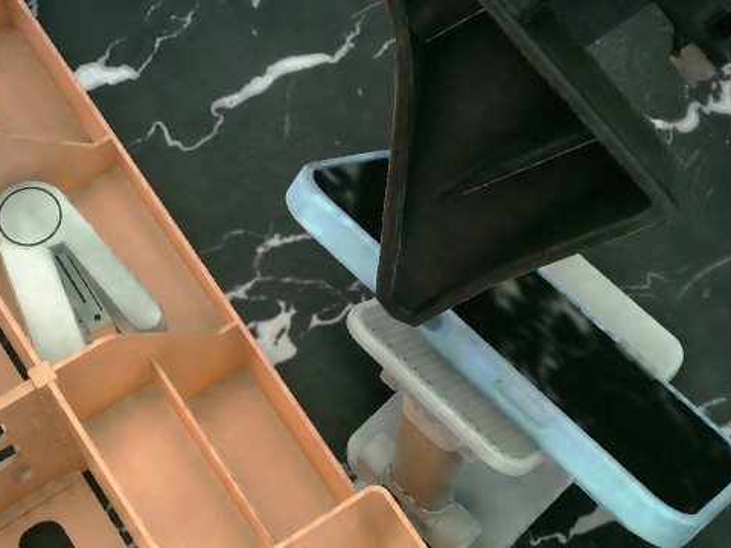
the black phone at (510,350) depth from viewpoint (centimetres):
48.2
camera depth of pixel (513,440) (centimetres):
46.6
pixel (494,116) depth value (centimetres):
36.6
